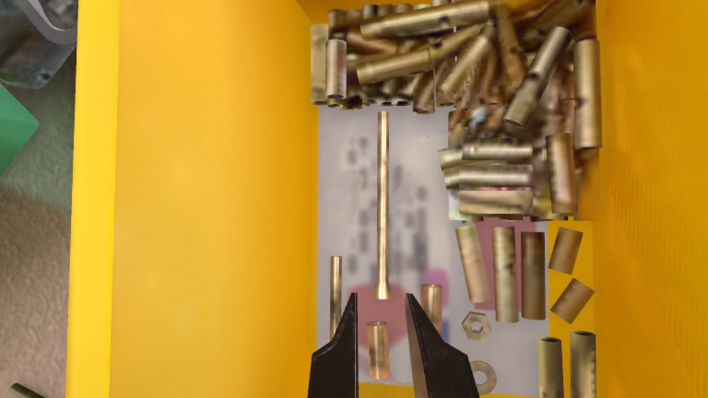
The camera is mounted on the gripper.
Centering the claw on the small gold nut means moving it 0.040 m right and 0.022 m down.
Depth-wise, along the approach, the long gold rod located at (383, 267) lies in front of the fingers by 0.027 m.
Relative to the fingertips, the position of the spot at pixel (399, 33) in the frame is higher.
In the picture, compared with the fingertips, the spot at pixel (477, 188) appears higher.
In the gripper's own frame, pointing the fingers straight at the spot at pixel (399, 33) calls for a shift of 0.008 m right and 0.076 m up.
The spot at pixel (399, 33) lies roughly 0.098 m from the fingertips.
